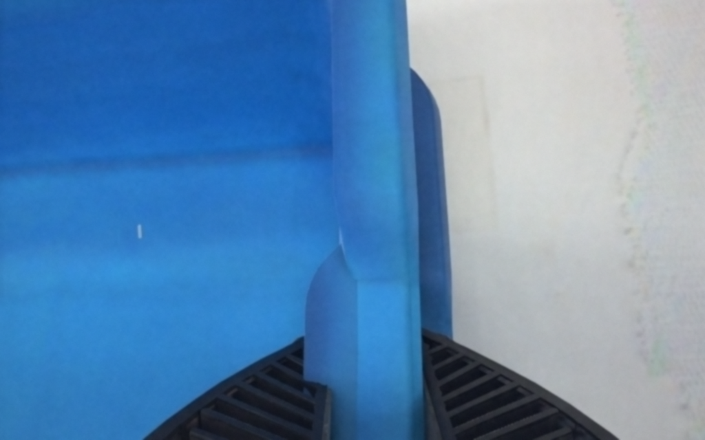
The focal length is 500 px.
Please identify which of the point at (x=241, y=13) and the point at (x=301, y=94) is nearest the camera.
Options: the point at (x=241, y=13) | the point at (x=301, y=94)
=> the point at (x=241, y=13)
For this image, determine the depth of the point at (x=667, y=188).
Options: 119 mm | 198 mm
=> 198 mm
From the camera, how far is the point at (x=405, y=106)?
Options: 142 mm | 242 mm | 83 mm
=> 83 mm
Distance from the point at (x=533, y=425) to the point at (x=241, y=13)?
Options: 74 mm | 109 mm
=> 109 mm
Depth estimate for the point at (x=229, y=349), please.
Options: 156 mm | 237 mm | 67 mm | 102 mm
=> 156 mm
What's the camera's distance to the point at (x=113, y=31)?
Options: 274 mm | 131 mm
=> 131 mm
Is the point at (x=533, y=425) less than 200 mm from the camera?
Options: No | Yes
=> Yes
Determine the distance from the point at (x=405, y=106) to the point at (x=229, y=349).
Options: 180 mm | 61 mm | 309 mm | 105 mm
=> 105 mm
